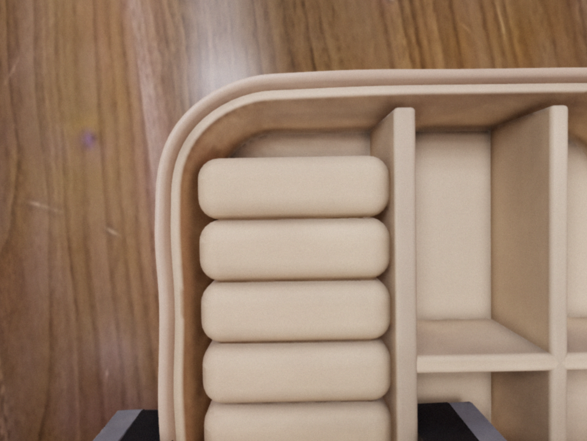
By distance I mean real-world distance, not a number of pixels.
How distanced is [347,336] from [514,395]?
41 millimetres

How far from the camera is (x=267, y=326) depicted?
2.80 inches

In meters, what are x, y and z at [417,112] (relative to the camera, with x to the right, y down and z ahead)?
(0.025, -0.022, 0.079)

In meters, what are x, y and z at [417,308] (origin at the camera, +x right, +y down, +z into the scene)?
(0.029, 0.021, 0.092)

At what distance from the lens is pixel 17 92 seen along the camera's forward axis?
0.173 meters

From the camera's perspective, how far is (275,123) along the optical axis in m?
0.084

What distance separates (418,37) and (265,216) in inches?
5.70

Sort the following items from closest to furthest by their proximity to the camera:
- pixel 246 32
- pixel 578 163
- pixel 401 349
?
pixel 401 349
pixel 578 163
pixel 246 32

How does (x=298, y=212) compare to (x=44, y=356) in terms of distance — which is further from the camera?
(x=44, y=356)

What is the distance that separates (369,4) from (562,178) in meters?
0.139

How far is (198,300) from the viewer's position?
7.8 cm

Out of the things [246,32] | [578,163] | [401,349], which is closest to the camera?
[401,349]

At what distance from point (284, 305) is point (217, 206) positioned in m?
0.022

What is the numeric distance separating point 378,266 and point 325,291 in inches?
0.42

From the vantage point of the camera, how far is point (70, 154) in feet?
0.571

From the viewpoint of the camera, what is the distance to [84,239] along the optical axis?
0.175 meters

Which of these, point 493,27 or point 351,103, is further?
point 493,27

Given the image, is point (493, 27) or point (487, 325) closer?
point (487, 325)

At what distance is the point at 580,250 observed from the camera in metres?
0.092

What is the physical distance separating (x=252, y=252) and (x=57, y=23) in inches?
6.70

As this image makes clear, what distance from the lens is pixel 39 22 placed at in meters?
0.173

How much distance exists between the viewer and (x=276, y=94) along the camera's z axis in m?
0.068

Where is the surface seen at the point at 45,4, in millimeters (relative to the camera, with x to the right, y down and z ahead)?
(-111, -96, 173)
